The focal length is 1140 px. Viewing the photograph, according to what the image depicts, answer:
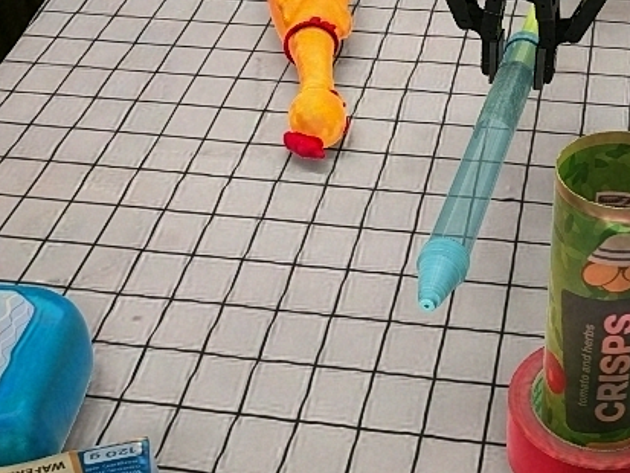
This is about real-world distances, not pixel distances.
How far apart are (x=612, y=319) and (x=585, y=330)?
0.056 feet

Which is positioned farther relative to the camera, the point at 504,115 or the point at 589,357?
the point at 504,115

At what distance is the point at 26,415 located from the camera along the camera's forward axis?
0.649 m

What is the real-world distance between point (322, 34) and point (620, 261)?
510 millimetres

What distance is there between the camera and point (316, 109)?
2.939 ft

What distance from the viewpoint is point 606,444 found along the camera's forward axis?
609 millimetres

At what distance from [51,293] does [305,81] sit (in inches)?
12.23

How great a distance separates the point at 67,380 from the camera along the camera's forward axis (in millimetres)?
686

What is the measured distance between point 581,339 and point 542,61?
30.9cm

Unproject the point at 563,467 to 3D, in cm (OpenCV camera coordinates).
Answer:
(13.4, 12.5, 60.3)

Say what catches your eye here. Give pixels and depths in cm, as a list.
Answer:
- rubber chicken (304,17): 98.9 cm
- blue tube toy (462,223): 68.2 cm

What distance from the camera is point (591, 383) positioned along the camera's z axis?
1.909 feet

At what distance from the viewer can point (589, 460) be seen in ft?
1.966

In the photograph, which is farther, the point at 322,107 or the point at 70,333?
the point at 322,107

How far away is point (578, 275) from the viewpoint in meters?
0.543

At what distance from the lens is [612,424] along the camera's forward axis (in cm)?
59.9

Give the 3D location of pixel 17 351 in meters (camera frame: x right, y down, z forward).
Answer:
(-0.173, 0.068, 0.684)

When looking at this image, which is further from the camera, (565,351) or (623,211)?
(565,351)
